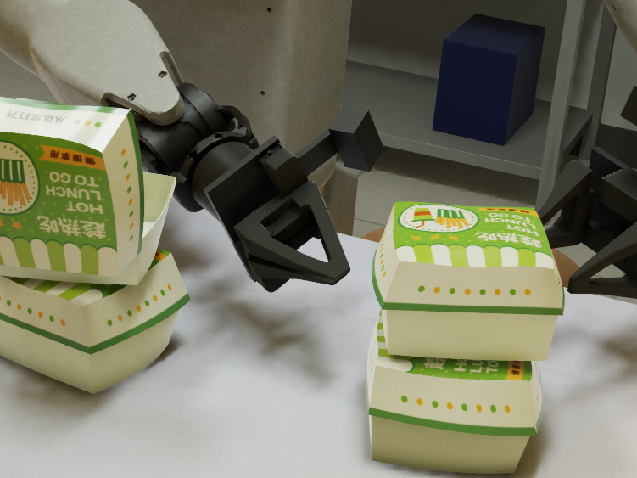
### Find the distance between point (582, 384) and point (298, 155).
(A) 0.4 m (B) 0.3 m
(B)

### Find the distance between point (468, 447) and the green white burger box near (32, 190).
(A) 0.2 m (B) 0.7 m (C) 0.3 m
(C)

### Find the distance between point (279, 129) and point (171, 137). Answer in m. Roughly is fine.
0.2 m.

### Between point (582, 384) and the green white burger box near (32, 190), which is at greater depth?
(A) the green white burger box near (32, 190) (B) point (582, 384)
(B)

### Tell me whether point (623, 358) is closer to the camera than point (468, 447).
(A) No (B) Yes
(A)

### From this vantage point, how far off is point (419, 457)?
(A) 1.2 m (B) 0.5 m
(A)

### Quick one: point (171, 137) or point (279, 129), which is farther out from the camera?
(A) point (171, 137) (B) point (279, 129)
(B)

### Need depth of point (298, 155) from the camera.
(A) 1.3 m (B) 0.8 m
(A)

